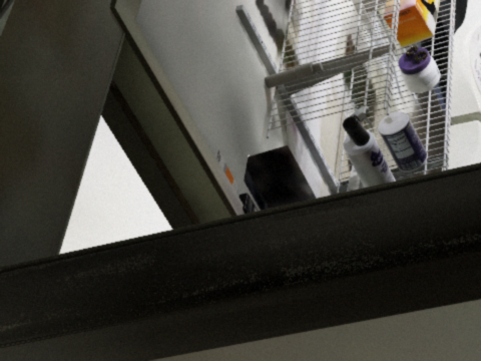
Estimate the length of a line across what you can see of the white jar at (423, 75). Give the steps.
Real size ≈ 10.0 cm
Endpoints: (405, 85), (438, 68)
Size in the image = √((438 - 405)² + (85 - 68)²) = 37 px
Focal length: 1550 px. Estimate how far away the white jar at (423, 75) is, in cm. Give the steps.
Distance = focal length · real size / size in the image = 1550 · 10.0 / 37 = 418.9 cm
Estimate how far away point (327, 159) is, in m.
4.141
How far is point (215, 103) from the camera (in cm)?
347.9
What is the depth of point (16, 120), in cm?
260.1
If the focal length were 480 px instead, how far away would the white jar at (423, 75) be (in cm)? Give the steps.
Distance = focal length · real size / size in the image = 480 · 10.0 / 37 = 129.7 cm
